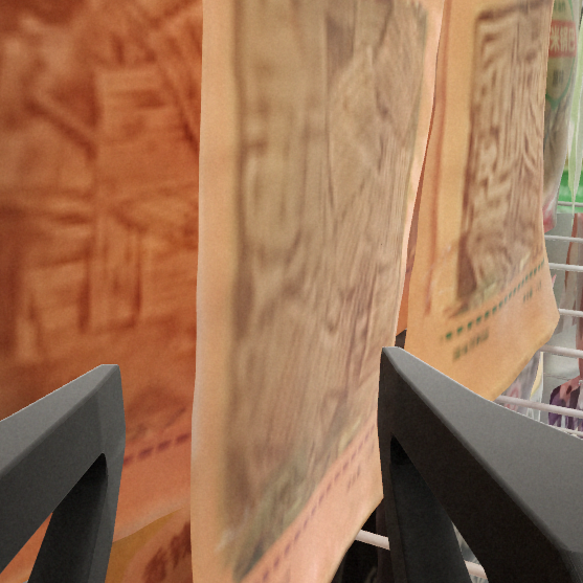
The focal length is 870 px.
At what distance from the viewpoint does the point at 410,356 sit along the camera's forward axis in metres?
0.123

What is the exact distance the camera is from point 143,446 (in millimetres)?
266

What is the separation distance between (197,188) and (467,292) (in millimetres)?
161

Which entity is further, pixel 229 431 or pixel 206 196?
pixel 229 431

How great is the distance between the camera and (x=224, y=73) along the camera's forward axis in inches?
6.25

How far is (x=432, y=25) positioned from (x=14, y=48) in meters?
0.139

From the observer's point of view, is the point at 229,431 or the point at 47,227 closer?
the point at 229,431

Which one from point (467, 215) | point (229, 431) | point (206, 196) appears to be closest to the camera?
point (206, 196)

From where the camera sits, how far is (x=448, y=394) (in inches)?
3.97

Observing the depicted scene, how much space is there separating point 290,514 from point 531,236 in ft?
0.856

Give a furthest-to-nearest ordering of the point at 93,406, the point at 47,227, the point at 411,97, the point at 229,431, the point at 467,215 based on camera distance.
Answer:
the point at 467,215 → the point at 411,97 → the point at 47,227 → the point at 229,431 → the point at 93,406

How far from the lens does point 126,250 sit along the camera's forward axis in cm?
23.5

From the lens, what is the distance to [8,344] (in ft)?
0.729

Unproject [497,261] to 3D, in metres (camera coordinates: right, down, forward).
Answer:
(0.091, -0.013, 0.387)

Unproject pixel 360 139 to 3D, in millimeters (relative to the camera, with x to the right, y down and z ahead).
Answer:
(18, -40, 229)

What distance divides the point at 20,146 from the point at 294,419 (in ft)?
0.308

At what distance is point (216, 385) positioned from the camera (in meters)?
0.177

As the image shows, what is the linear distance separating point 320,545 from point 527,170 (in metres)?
0.228

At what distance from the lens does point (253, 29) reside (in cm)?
16.6

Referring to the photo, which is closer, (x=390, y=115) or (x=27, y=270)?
(x=27, y=270)

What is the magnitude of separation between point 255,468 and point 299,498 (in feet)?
0.109

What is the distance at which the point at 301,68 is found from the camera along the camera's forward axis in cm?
18.7

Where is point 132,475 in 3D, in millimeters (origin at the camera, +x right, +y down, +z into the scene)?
(-49, 56, 268)
